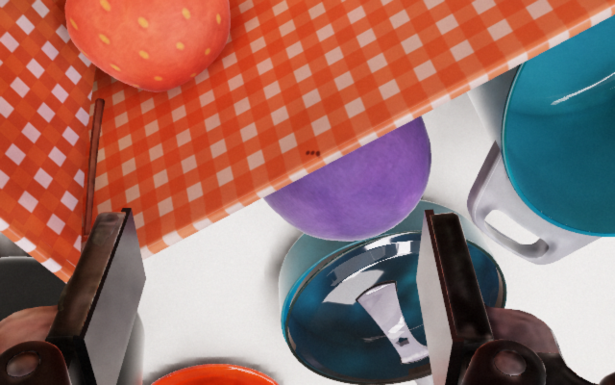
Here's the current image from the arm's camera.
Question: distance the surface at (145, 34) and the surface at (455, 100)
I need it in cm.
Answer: 14.8

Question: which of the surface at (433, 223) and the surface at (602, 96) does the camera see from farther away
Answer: surface at (602, 96)

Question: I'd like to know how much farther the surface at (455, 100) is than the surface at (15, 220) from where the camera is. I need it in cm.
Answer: 10.6

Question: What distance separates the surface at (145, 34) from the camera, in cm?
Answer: 19.7

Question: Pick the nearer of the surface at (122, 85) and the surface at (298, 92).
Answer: surface at (298, 92)

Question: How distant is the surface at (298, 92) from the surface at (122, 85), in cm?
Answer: 7.2

